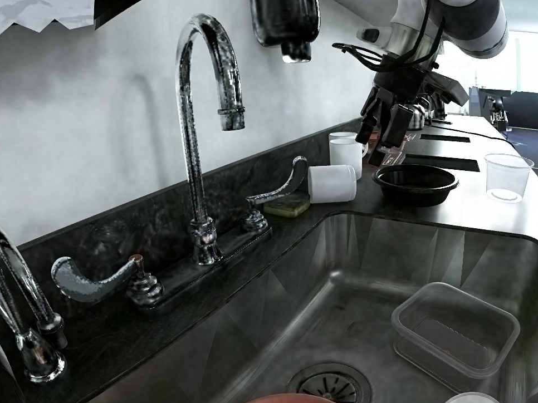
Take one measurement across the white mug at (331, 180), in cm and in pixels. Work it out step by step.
True span ≈ 6.9 cm
Edges: (331, 165), (333, 202)
Span in pixels = √((333 − 331)² + (202 − 165)²) = 37 px
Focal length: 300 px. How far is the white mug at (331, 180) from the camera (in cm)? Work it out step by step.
Distance from the camera = focal length × true span / span in pixels = 300 × 6.9 / 37 = 55.9 cm
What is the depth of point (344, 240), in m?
0.542
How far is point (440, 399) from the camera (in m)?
0.259
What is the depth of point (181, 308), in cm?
31.4
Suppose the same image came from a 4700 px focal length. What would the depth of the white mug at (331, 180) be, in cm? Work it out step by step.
Distance from the camera = focal length × true span / span in pixels = 4700 × 6.9 / 37 = 876.5 cm
